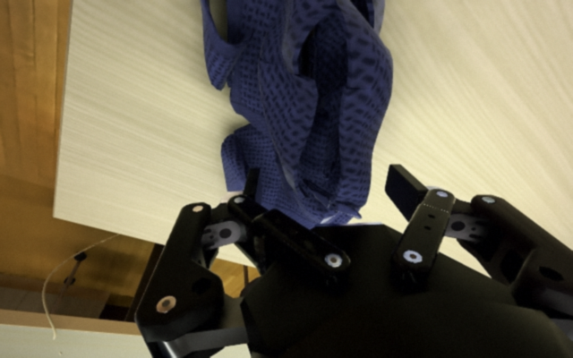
Would lining up on the spot at (403, 51) mean heading right? -> yep
How much should the hand move up or down, in its own frame, to line up with the spot at (403, 51)? -> up: 7.7 cm
Is the spot at (89, 37) left or right of the robot hand? -> left
Along the tool's pointing axis, how far past the tip is the spot at (89, 37)? -> 1.9 cm
